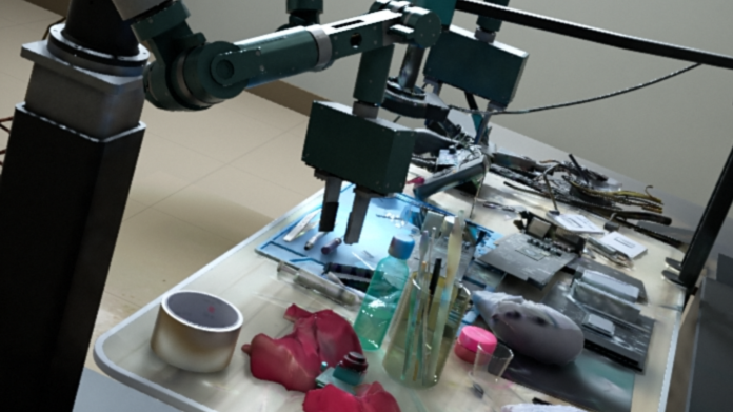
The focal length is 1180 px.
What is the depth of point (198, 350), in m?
1.229
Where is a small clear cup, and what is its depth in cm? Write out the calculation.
Position in the image: (492, 364)
Endpoints: (488, 384), (497, 342)
Apparent span = sqrt((497 - 488)**2 + (384 - 342)**2) = 43 px
True span ~ 5.5 cm
Distance from the camera = focal length * true span / apparent span = 1180 * 5.5 / 43 = 150.9 cm
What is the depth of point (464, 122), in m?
2.435
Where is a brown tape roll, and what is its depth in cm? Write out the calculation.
Position in the image: (183, 330)
Endpoints: (155, 319), (236, 342)
Apparent span = sqrt((236 - 155)**2 + (342 - 319)**2) = 84 px
True span ~ 8.8 cm
Distance from the camera = focal length * true span / apparent span = 1180 * 8.8 / 84 = 123.6 cm
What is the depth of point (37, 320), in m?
1.681
